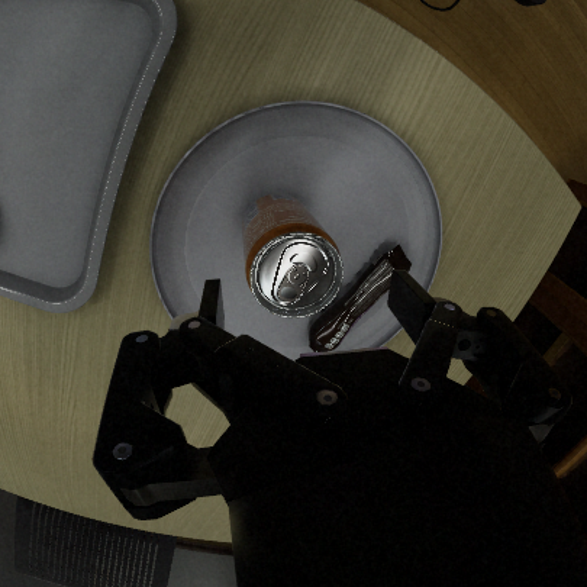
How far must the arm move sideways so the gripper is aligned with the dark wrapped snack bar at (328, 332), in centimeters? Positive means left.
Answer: -4.7
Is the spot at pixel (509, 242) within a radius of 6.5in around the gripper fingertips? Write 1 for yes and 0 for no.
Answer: 0
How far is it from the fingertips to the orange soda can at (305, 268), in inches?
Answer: 0.6
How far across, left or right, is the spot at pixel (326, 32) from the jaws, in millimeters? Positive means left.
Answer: -36
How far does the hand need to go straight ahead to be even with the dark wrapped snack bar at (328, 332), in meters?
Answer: 0.098
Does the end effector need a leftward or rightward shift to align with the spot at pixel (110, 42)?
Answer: left
